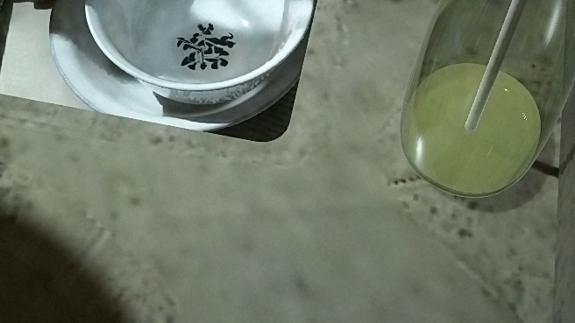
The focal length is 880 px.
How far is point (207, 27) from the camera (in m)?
0.628
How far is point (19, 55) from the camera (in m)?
0.636
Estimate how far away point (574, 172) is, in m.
0.369
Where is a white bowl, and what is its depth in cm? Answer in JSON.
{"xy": [180, 25], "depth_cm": 62.9}
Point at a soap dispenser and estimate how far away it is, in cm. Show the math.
Position in the image: (466, 62)
Endpoints: (423, 37), (569, 92)
Span in the image = √((569 − 423)² + (92 − 37)²) = 156 px
True span ≈ 5.7 cm
Distance = focal length × true span ÷ span in the image = 880 × 5.7 ÷ 156 = 32.2 cm
